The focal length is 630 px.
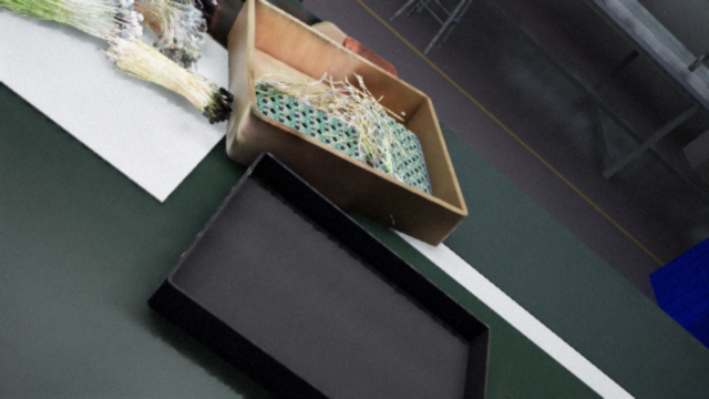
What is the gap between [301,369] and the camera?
0.474m

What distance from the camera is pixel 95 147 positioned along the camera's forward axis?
48.5 centimetres

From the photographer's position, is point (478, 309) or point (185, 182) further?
point (478, 309)

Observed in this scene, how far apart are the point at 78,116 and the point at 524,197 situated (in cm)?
66.5

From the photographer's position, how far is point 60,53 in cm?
52.5

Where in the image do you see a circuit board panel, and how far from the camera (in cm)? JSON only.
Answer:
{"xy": [403, 163], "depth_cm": 72.7}

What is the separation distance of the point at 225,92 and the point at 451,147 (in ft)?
1.329

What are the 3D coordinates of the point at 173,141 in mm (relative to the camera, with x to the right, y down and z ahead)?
(-157, -50, 544)

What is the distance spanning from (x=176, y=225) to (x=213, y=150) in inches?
4.18

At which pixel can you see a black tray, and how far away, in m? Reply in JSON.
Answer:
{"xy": [268, 304], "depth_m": 0.494}

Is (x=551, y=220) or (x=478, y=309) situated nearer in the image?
(x=478, y=309)

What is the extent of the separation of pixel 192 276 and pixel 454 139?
55.6cm

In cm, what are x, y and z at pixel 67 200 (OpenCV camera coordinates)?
(-20.2, 0.0, 44.3)

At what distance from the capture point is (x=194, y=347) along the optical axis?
0.432m

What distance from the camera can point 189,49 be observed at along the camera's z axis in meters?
0.606

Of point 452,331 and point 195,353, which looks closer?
point 195,353

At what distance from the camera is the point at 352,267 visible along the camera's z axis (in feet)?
1.928

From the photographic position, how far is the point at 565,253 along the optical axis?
922mm

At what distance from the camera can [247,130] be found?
0.557 meters
